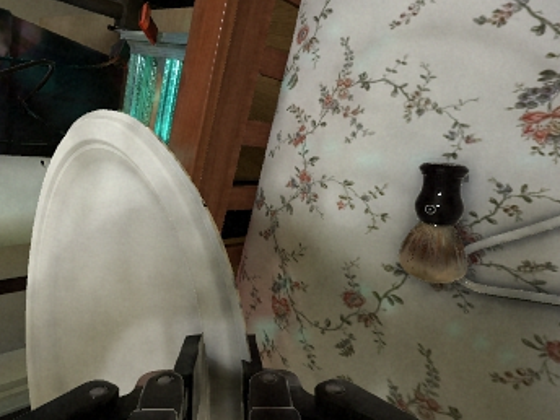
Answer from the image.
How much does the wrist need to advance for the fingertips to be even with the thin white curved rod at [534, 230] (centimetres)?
11.7
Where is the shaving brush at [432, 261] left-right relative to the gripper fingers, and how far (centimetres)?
17.5 right
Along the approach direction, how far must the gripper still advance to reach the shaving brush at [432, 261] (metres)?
0.144
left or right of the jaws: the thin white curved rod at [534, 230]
right
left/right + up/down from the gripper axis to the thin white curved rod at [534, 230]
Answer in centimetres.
23.9 right, then 4.6 up
